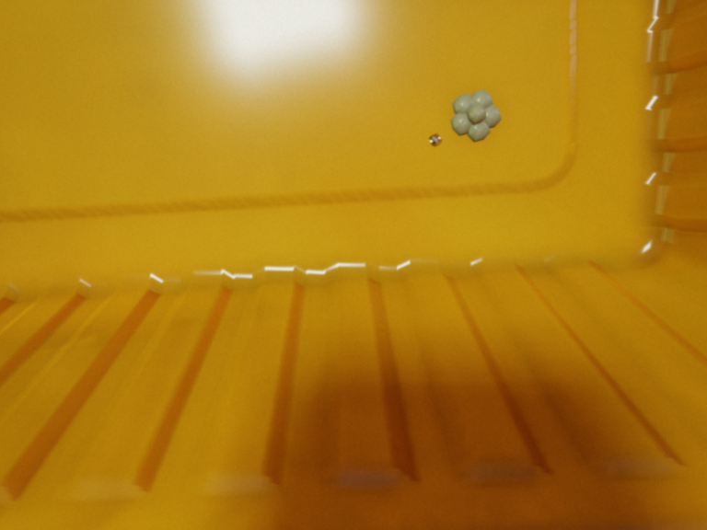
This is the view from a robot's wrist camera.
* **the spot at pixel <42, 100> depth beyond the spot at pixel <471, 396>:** 1.1 in.
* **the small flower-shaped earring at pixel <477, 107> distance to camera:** 3.7 in.
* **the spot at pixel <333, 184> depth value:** 3.8 in.
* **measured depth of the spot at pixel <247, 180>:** 3.8 in.
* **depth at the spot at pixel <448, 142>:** 3.8 in.
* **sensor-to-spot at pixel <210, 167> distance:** 3.8 in.
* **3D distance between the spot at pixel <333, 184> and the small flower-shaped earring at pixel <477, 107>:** 1.2 in.
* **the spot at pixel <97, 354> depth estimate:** 3.0 in.
